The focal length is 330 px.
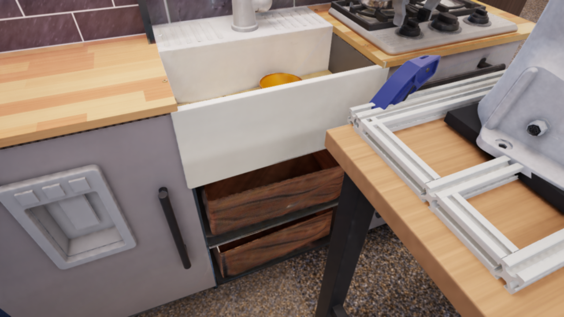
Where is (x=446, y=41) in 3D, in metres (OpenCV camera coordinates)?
(0.281, -0.200, 0.559)

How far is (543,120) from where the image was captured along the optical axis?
12.10 inches

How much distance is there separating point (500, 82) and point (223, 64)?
1.384ft

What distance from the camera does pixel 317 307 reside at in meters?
0.66

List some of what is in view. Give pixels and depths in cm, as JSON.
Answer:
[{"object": "faucet", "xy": [240, 11], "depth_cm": 57.2}, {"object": "stove knob", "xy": [410, 25], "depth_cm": 55.4}]

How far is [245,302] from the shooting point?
30.01 inches

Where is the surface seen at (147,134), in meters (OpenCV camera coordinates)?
(-0.179, -0.033, 0.436)

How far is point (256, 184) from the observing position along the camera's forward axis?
78.2 cm

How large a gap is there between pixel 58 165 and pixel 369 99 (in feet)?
1.53

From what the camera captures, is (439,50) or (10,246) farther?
(439,50)

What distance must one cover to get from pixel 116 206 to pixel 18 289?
0.23 meters

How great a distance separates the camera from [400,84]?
0.38 m

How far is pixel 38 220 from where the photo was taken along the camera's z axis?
1.492 ft

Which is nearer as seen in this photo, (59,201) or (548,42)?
(548,42)

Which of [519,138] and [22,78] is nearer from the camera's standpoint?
[519,138]

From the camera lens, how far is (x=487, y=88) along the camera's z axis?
0.43m

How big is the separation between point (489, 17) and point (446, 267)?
0.59 m

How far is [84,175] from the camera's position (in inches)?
16.74
